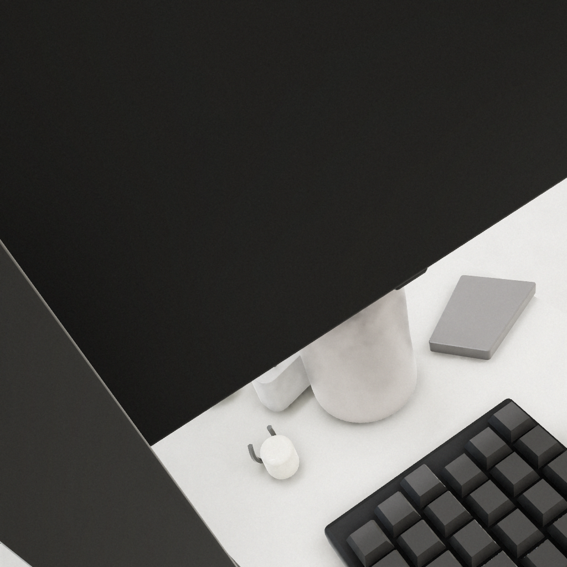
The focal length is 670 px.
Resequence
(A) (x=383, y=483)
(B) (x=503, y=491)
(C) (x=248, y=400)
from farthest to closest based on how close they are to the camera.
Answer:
1. (C) (x=248, y=400)
2. (A) (x=383, y=483)
3. (B) (x=503, y=491)

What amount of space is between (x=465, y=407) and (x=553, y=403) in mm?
49

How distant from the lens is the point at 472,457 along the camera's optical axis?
14.07 inches

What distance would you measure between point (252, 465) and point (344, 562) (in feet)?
0.295

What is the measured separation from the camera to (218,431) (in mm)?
430

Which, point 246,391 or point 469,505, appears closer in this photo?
point 469,505

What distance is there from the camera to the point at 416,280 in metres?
0.479

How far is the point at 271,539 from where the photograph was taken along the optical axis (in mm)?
371

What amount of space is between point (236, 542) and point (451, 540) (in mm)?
120

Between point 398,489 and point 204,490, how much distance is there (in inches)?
4.70

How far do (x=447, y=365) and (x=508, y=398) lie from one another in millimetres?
53

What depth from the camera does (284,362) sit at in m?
0.415

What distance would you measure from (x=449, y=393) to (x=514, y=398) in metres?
0.037

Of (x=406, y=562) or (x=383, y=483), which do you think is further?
(x=383, y=483)

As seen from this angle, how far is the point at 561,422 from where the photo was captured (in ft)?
1.238

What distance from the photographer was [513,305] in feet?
1.407

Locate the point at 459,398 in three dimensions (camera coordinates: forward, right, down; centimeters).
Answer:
(40.4, 10.5, 6.9)

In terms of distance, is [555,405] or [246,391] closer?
[555,405]

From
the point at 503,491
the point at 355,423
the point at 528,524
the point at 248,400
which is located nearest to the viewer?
the point at 528,524

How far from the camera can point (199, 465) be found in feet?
1.365

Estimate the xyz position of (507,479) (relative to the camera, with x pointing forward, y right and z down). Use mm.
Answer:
(336, 112, 98)

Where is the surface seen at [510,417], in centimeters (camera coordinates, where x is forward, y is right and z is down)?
(35.8, 12.0, 7.1)

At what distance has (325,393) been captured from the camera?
1.301 feet
